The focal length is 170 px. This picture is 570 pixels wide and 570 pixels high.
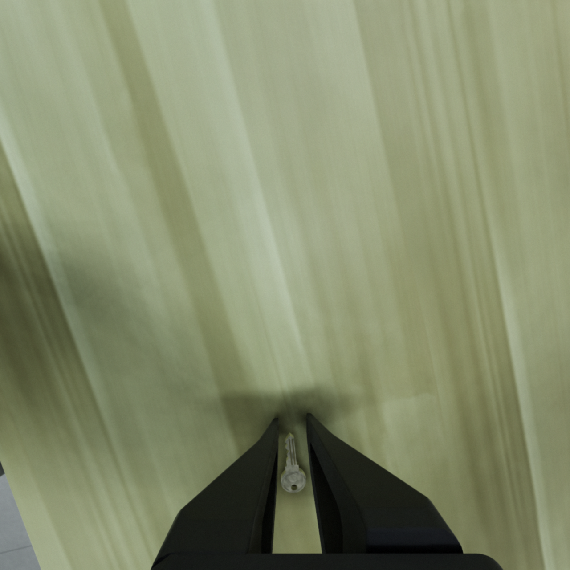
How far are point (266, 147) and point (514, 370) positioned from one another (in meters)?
0.209

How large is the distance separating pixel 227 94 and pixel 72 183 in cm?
10.1

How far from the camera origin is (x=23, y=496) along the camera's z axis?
4.16 inches

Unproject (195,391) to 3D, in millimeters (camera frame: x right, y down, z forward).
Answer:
(-56, 66, 104)

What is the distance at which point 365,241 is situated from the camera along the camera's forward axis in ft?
0.330

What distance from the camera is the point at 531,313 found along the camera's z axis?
0.348ft

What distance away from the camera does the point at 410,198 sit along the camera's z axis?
0.327 ft

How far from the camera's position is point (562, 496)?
0.378 feet

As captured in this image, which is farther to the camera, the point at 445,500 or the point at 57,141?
the point at 445,500

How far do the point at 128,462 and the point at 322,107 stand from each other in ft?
0.805

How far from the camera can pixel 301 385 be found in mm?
105

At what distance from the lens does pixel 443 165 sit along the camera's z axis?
0.325 ft

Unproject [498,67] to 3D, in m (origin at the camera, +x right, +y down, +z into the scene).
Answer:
(0.123, -0.125, 0.096)

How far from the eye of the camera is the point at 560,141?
0.100 meters

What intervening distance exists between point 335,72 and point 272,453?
19.4 cm
